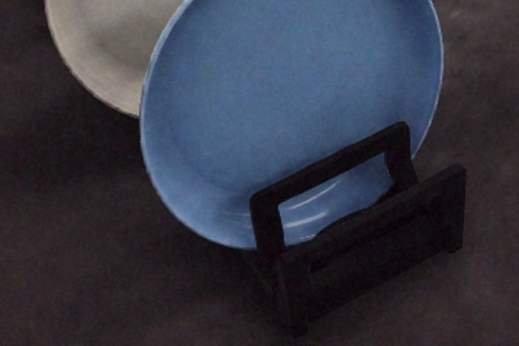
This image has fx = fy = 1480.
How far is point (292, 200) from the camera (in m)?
0.908
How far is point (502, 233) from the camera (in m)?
0.912
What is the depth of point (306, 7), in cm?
86.5
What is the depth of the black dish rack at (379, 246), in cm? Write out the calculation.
Actual span ≈ 13.9 cm
Edge pixels: (256, 276), (460, 164)
Span in the image = √((460 − 256)² + (276 − 164)²) = 233 px
Depth = focal length × actual span ÷ span in the image = 1480 × 13.9 ÷ 233 = 88.3 cm
